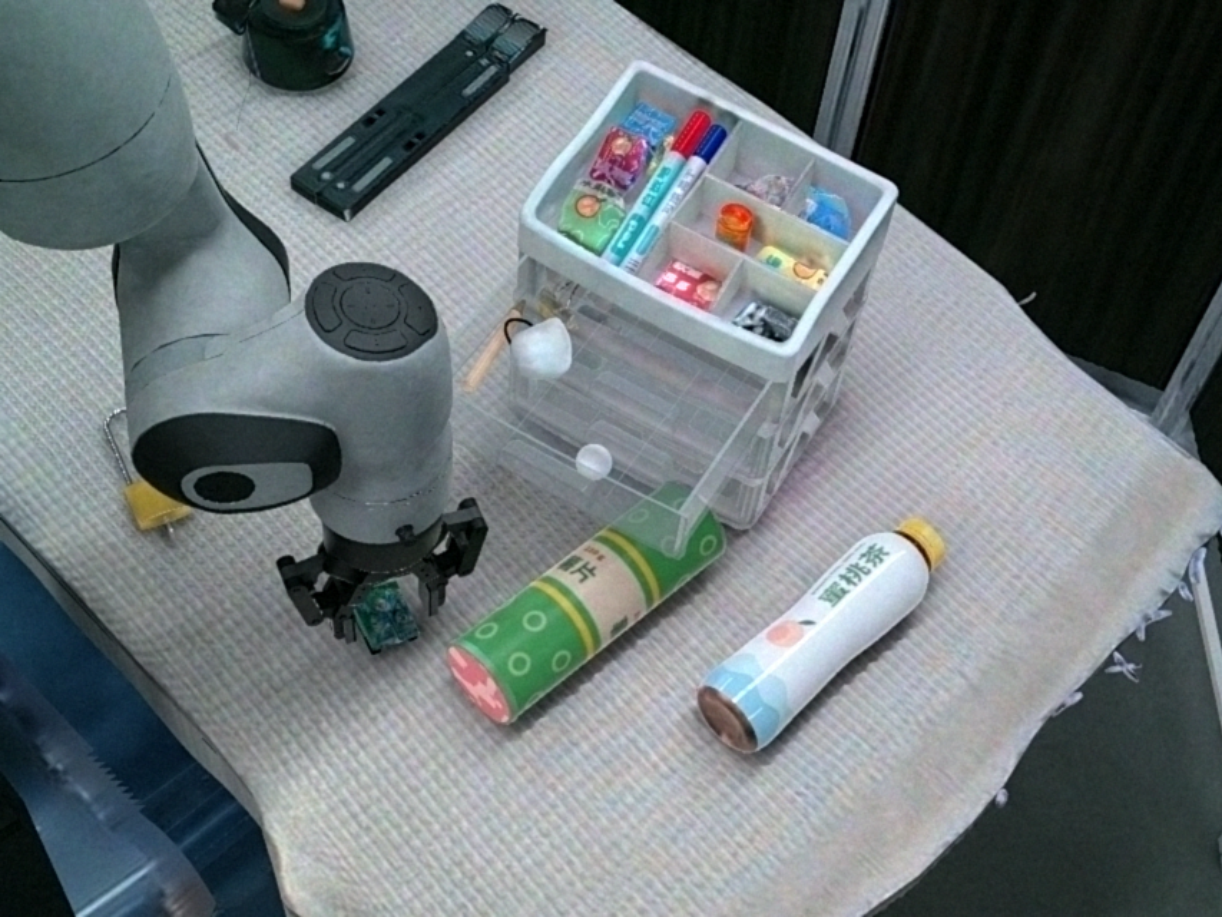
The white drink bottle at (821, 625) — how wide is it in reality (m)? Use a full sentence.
A grasp on the white drink bottle at (821, 625) requires a jaw opening of about 0.05 m.
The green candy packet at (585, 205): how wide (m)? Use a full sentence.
The true width of the green candy packet at (585, 205) is 0.04 m.
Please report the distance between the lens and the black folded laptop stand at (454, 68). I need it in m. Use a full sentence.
The distance from the camera to the black folded laptop stand at (454, 68) is 1.57 m.
